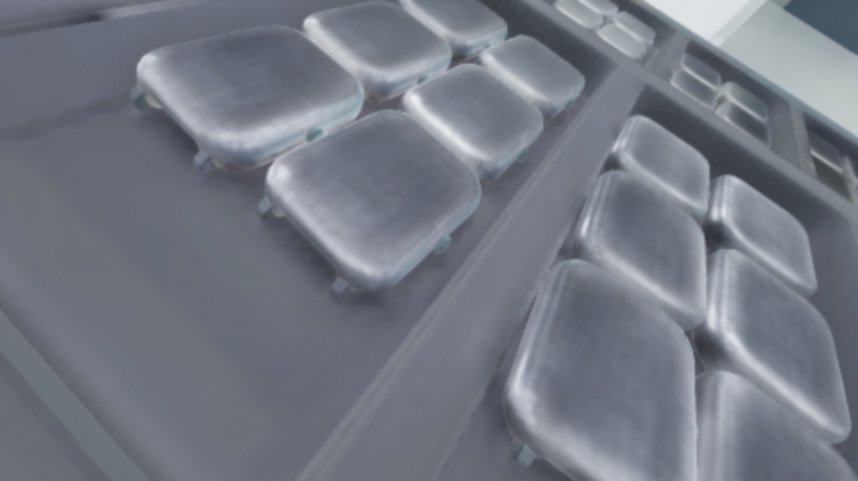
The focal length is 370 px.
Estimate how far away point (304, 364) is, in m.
0.066
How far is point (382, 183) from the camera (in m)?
0.082
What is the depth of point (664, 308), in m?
0.090
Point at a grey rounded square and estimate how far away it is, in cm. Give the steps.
Position in the image: (418, 194)
Endpoints: (316, 140), (424, 257)
Size in the image = √((424 - 316)² + (257 - 140)²) = 159 px
True size ≈ 3.6 cm
Distance from the camera = focal length · true size / size in the image = 370 · 3.6 / 159 = 8.4 cm
